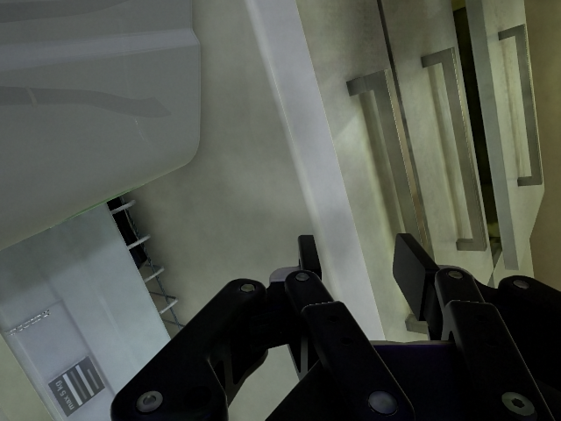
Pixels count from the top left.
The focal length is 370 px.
(1) If you measured straight from point [200, 2] to point [530, 417] with a ruler, what would you get?
Solution: Estimated: 0.219 m.
(2) Which is closer to where the photo was taken from, point [200, 2] or point [530, 417]?
Solution: It's point [530, 417].
(3) For my depth test, please say which of point [490, 72] and point [493, 410] is the farther object.
Solution: Point [490, 72] lies farther out.
(4) what is distance of point [209, 203] to the camera
Solution: Looks like 0.268 m.
(5) How far off is point [490, 72] from point [460, 366]?
Solution: It's about 0.514 m.
(6) Find the real distance, not the image one, between point [507, 117] and point [493, 410].
Solution: Around 0.593 m, point to point.
(7) Which object has the greater depth, point [460, 366] or point [507, 117]?
Solution: It would be point [507, 117].
